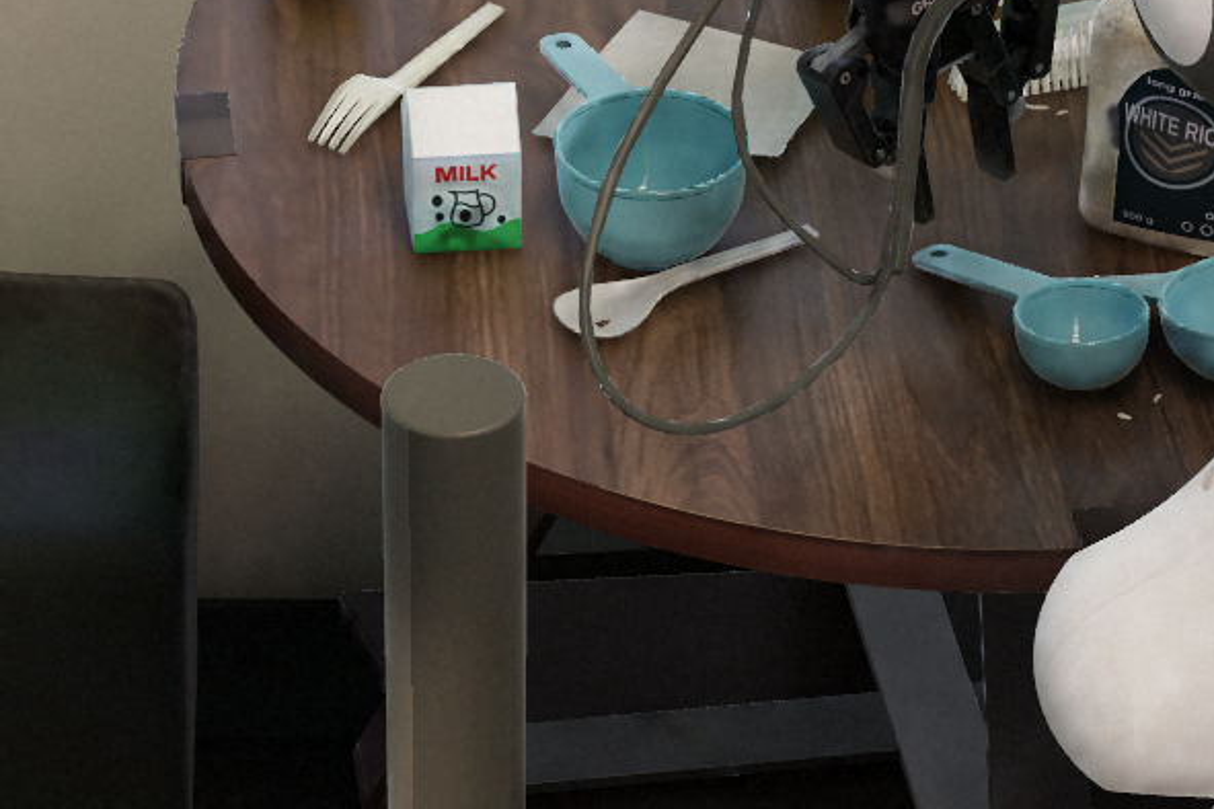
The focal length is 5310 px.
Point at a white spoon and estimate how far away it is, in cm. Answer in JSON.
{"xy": [646, 290], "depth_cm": 245.9}
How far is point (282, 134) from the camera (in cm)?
256.8
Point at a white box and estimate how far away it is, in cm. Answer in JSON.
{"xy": [481, 161], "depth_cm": 246.1}
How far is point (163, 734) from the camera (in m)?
3.204
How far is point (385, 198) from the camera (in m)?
2.525
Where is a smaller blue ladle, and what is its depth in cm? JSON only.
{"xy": [1065, 335], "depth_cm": 243.5}
